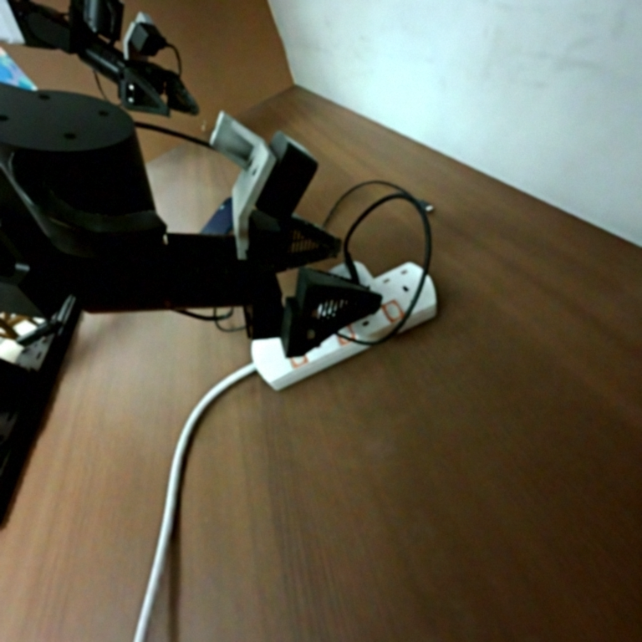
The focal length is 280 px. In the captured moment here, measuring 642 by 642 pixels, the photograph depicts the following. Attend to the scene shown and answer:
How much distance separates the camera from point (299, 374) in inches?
11.74

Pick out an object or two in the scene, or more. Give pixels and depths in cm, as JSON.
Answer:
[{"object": "black charging cable", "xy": [428, 235], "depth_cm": 19.2}, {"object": "white power cord", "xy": [165, 537], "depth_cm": 24.4}]

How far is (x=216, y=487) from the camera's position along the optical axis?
0.27 m

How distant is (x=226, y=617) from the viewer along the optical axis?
8.14 inches

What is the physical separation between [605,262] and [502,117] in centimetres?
21.5

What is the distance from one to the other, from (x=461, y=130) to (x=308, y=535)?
1.776 ft

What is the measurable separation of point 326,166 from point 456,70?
0.28 meters

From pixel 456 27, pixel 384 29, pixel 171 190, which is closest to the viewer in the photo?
pixel 456 27

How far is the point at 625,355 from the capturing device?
0.23 m

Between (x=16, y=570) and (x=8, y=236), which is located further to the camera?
(x=16, y=570)

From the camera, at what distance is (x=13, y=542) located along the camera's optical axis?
300mm

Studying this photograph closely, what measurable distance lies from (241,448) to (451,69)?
548 mm

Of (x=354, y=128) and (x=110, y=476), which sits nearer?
(x=110, y=476)

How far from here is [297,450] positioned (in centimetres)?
26.2

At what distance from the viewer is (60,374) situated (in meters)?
0.46

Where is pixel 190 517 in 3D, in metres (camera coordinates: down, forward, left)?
(0.178, 0.258, 0.119)

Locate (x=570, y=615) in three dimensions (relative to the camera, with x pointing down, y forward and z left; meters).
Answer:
(0.165, 0.159, -0.140)

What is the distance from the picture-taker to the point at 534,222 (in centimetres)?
33.3
